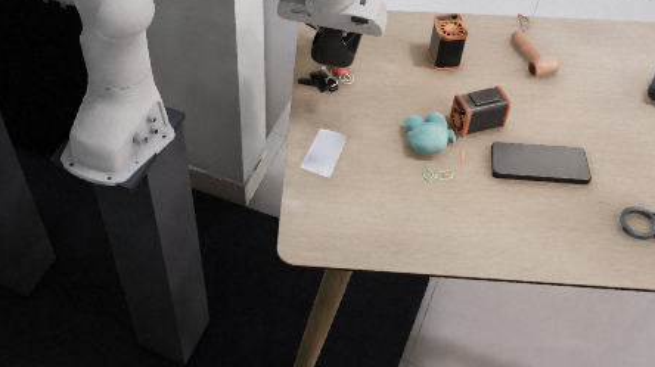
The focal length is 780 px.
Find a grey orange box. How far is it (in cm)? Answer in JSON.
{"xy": [469, 106], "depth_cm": 149.0}
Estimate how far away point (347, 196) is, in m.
1.447
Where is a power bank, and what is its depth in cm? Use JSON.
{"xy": [540, 162], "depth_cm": 146.8}
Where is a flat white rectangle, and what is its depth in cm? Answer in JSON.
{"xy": [331, 151], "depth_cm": 151.8}
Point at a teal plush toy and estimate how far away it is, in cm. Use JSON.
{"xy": [434, 140], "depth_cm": 147.7}
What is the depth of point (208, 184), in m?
2.390
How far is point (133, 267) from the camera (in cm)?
176.9
